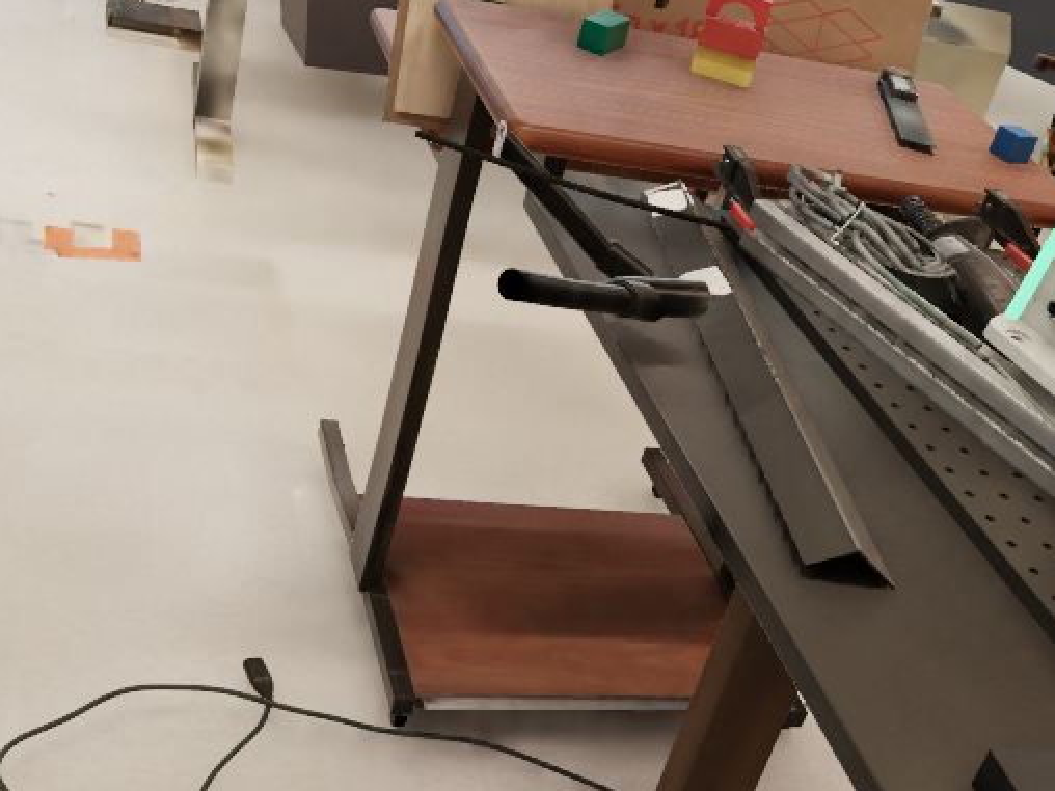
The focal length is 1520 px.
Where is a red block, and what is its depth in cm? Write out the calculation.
Pixel: (732, 36)
Opposite edges: (702, 27), (762, 44)
Size in pixels = √((762 - 702)² + (44 - 27)²) = 62 px
Physical size ≈ 6.1 cm
Depth = focal length × physical size / size in pixels = 1520 × 6.1 / 62 = 149.5 cm
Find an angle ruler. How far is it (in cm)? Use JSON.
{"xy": [904, 117], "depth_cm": 154.0}
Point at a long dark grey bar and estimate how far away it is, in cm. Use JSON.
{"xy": [767, 385], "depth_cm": 95.4}
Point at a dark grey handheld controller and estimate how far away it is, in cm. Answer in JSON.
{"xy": [977, 279], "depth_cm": 113.6}
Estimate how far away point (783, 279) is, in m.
1.122
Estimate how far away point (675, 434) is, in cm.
90.6
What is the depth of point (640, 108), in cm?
137.9
